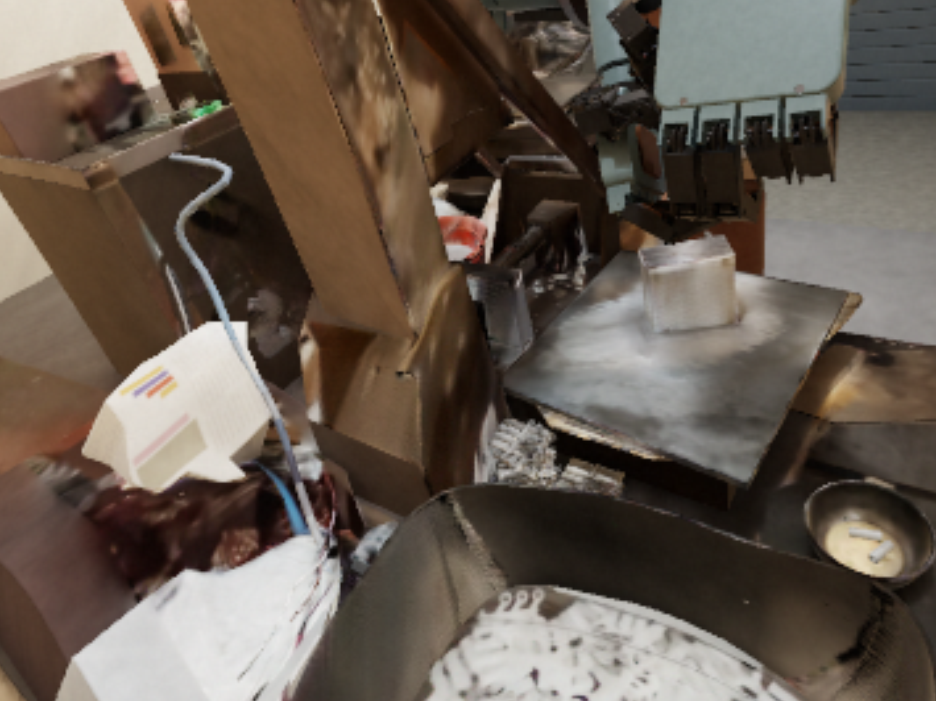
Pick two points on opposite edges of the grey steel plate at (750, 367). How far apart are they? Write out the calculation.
Real size ≈ 29.2 cm
Edges: (573, 300), (798, 391)
Apparent size = √((798 - 573)² + (391 - 300)²) = 243 px
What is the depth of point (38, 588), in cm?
62.3
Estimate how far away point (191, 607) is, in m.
0.576
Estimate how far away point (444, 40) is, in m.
0.571
